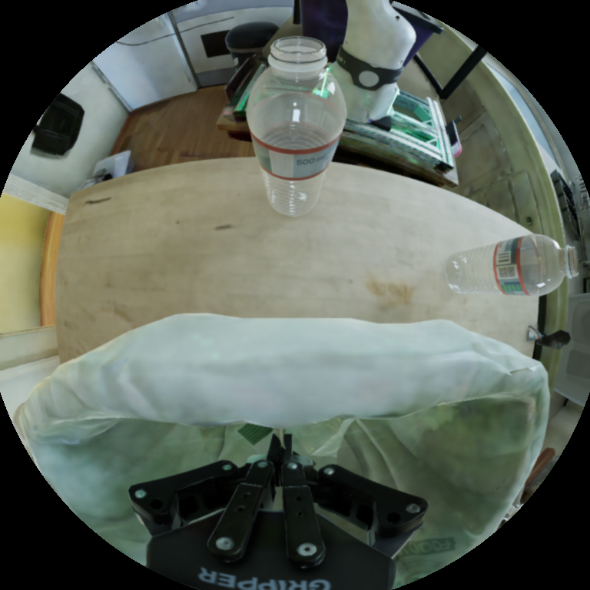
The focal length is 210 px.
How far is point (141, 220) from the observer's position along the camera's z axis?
234 mm

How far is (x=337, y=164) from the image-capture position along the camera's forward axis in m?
0.245

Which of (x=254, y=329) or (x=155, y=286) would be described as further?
(x=155, y=286)

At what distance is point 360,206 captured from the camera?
0.807 feet

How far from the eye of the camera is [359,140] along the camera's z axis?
368 millimetres

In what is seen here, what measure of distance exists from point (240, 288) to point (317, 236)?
108 mm

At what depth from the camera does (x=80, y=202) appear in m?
0.226

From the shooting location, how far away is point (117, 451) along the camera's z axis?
0.263 ft

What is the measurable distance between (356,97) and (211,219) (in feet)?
1.136

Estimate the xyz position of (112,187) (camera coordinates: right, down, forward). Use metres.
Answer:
(-0.302, -0.179, 0.230)

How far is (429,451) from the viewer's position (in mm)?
76

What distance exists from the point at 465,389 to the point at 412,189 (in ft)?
0.992

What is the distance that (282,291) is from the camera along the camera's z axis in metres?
0.243

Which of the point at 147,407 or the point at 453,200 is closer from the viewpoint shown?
the point at 147,407

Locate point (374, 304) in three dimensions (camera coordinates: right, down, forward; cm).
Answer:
(9.6, 1.2, 24.7)

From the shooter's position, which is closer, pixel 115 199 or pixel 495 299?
pixel 115 199

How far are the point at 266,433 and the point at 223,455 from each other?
0.280 ft

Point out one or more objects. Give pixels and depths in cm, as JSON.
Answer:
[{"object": "open water bottle", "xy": [286, 147], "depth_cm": 10.6}]
